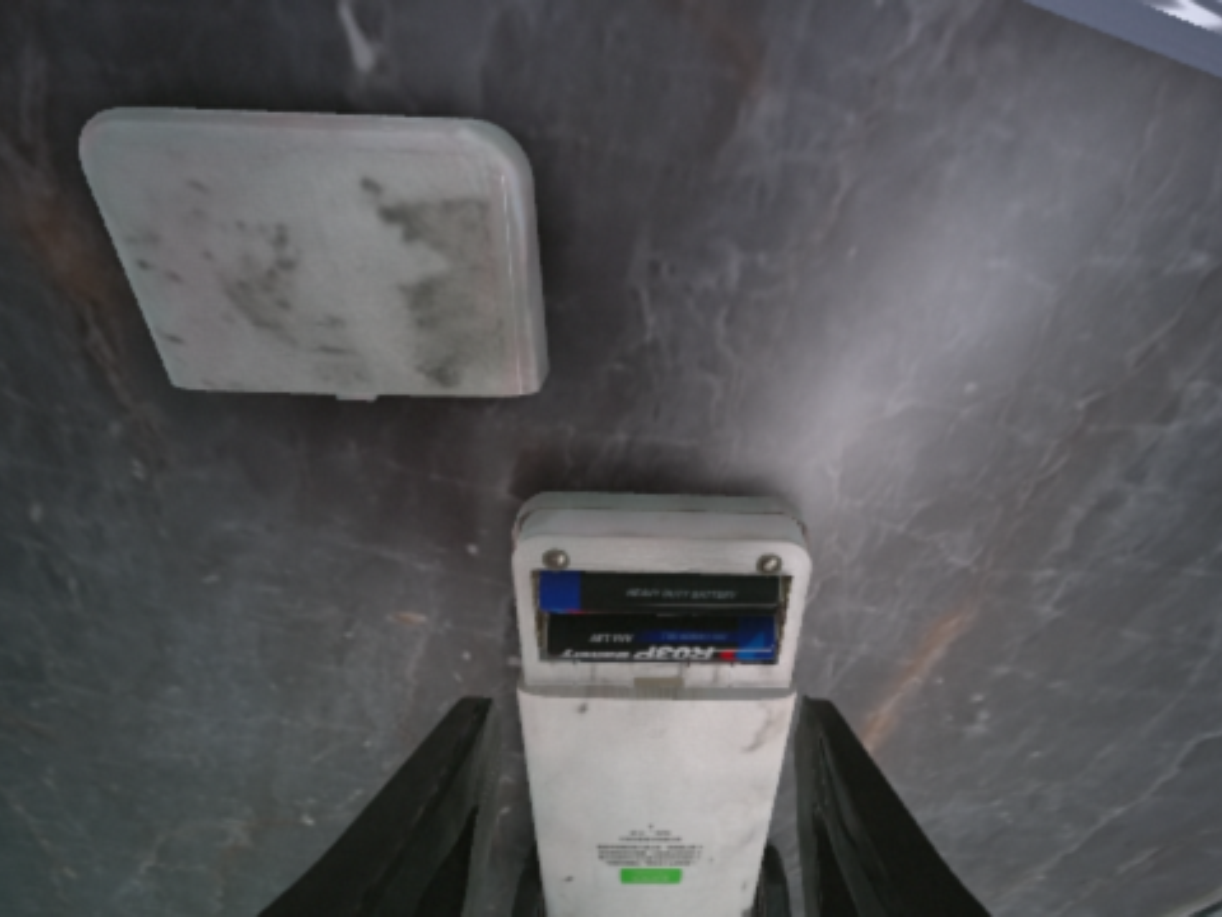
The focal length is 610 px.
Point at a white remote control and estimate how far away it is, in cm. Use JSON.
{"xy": [655, 821], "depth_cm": 13.6}
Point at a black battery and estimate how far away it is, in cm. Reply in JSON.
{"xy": [683, 599], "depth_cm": 10.5}
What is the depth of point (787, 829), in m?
0.170
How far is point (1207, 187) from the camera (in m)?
0.088
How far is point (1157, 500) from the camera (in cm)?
11.6
